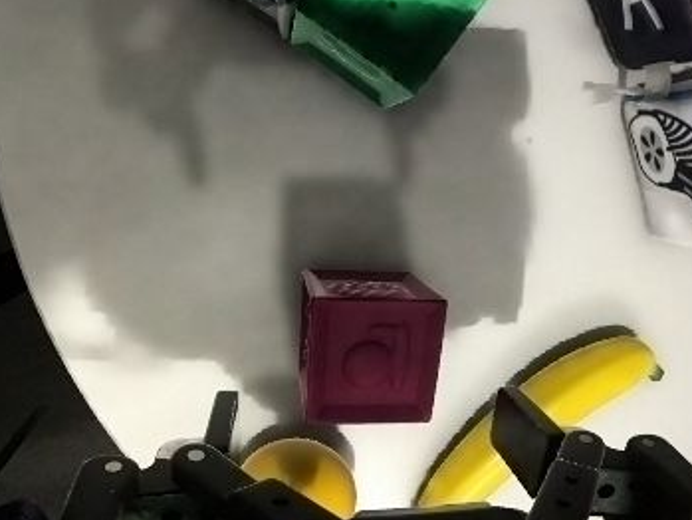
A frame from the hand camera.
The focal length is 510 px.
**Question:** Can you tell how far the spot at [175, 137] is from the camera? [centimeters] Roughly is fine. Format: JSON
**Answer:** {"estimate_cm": 22}

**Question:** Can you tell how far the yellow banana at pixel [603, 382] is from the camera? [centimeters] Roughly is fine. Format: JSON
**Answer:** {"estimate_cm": 24}

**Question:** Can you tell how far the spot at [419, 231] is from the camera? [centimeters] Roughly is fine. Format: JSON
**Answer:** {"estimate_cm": 24}

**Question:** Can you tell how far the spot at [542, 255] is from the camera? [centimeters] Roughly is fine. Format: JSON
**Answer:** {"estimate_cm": 26}

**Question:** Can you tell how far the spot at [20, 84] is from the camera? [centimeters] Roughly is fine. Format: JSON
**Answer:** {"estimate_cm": 20}

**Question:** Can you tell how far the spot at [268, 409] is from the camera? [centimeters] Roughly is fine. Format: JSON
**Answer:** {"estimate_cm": 25}

